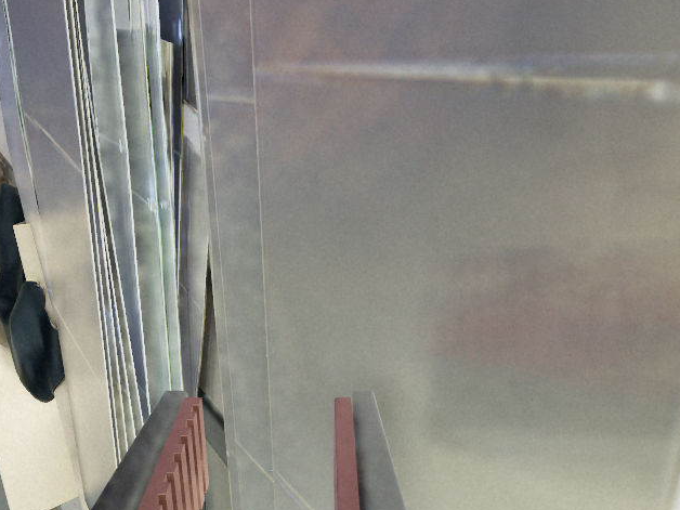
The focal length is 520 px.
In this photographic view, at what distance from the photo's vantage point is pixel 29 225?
38.7 centimetres

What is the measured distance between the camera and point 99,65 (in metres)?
0.202

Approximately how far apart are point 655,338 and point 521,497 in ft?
0.125

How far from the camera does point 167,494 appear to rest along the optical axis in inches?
2.94

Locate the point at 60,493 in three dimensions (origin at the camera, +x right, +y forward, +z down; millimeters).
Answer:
(-267, 500, 227)

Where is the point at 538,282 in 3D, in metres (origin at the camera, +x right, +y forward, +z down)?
(0.028, 0.076, 0.004)

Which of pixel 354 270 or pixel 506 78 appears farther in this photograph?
pixel 354 270

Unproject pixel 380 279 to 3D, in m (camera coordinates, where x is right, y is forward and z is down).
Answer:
(0.008, 0.102, 0.005)

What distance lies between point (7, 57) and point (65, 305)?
0.183 metres

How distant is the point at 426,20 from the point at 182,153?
13.9 cm

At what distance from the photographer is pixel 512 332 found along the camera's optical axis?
8.1cm

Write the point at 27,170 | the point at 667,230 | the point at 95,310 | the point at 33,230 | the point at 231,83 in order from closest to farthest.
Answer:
the point at 667,230 < the point at 231,83 < the point at 95,310 < the point at 27,170 < the point at 33,230

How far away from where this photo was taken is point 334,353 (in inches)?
4.74

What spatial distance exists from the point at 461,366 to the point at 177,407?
0.163ft

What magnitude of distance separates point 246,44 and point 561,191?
3.34 inches

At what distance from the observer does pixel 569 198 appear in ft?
0.228

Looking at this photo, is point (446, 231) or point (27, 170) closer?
point (446, 231)

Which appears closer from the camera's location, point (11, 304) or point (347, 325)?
point (347, 325)

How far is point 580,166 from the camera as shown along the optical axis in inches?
2.65

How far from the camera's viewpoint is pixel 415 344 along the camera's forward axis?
9.9 centimetres

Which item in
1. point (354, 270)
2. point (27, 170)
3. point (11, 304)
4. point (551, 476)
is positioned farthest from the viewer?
point (11, 304)

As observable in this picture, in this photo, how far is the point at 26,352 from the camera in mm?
411
